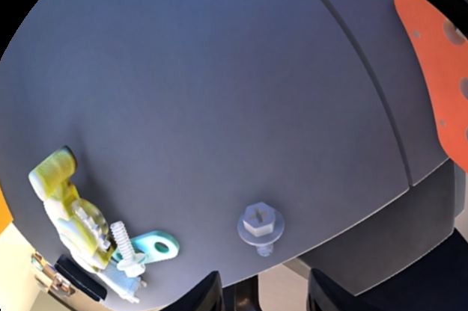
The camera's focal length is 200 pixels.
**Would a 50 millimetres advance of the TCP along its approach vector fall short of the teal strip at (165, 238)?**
yes

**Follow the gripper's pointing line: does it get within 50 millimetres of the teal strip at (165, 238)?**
no

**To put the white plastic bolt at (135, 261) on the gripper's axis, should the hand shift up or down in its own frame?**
down

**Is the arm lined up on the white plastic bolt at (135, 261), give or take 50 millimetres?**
no

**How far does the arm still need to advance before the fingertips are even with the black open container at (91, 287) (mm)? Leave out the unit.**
86

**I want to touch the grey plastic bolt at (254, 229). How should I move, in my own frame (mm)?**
5 to the left, 8 up, 39 forward

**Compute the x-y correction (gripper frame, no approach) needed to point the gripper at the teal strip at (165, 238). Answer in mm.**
86 to the left, 20 down

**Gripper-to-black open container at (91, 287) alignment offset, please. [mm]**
280 to the left, 152 down

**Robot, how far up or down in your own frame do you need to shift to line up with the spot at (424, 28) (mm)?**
142 up

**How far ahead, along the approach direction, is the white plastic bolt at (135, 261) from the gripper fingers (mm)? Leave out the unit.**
55

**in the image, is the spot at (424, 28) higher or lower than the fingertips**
higher

